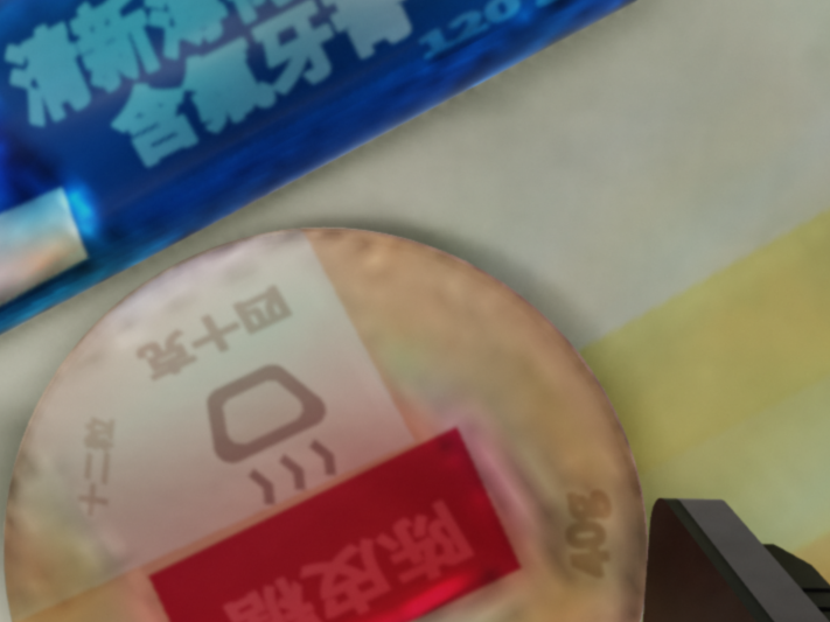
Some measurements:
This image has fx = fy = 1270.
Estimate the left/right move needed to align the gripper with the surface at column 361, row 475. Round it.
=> Probably 1 centimeter to the right.
